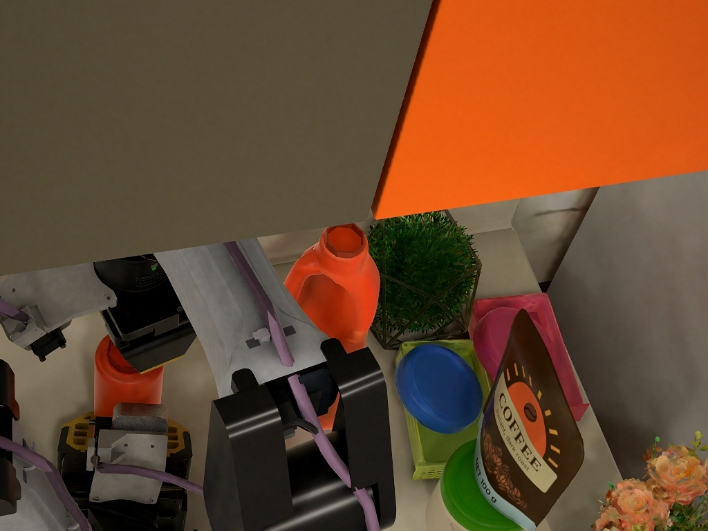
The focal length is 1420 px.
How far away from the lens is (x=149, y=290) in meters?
0.980

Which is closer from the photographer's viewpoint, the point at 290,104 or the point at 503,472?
the point at 290,104

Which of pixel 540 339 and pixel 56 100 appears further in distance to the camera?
pixel 540 339

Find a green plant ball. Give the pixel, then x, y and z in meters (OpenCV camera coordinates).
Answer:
[418,246], at (0.057, -0.017, 1.264)

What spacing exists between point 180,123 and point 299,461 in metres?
0.324

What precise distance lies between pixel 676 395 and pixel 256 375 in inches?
25.87

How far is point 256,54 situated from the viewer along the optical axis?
18.92 inches

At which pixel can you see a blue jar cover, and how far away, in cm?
(458,395), 126.6 cm

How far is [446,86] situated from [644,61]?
83 mm

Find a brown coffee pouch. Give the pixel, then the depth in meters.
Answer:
(539, 424), 1.055 meters

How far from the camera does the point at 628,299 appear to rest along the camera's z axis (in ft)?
4.450

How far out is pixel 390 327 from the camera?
4.284 ft

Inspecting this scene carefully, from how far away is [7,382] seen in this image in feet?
2.741

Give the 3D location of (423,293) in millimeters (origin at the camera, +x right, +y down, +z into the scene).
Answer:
(61, 25, 1251)

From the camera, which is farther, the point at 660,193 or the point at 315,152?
the point at 660,193

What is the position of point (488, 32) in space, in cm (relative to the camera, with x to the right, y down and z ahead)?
(4.8, -8.3, 50.7)

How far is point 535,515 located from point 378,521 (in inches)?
13.58

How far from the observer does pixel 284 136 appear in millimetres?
524

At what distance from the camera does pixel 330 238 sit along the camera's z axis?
1.084m

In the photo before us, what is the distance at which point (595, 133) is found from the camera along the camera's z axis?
0.584 metres

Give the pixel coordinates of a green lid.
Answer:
[453,487]
